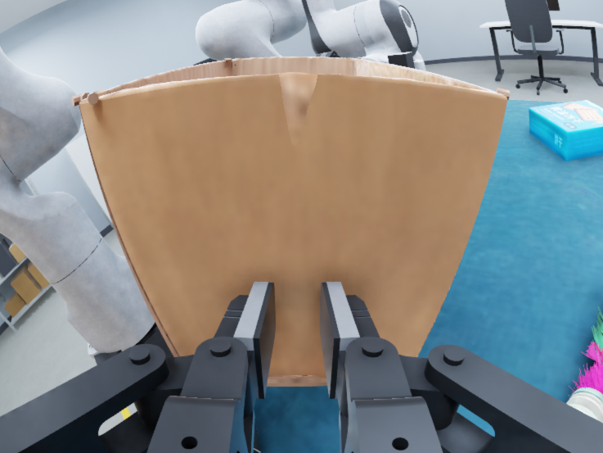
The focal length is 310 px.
In this picture, how far from the camera is the blue cookie box at pixel (x=563, y=131)?
14.0 inches
In this picture, how far from the camera is the surface at (x=221, y=210)?
3.6 inches
In this picture, how far from the camera is the surface at (x=428, y=197)?
3.6 inches
In this picture, how far from the camera is the surface at (x=56, y=215)?
11.9 inches
In this picture, how far from the camera is the surface at (x=398, y=255)?
4.1 inches
In this picture, how far from the camera is the surface at (x=297, y=328)?
5.1 inches
Let me check the distance from the surface at (x=428, y=197) to the surface at (x=221, y=210).
2.5 inches
